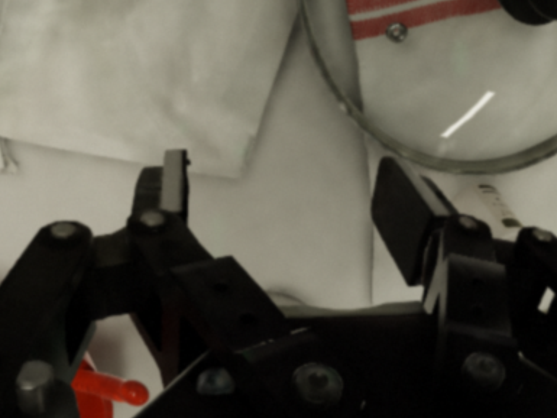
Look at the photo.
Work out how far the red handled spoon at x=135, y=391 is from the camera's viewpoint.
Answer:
0.265 m.
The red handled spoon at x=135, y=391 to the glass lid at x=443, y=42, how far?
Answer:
0.224 m.
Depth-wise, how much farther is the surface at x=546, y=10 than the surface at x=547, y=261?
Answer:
0.111 m.
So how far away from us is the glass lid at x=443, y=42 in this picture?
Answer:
0.258 m.
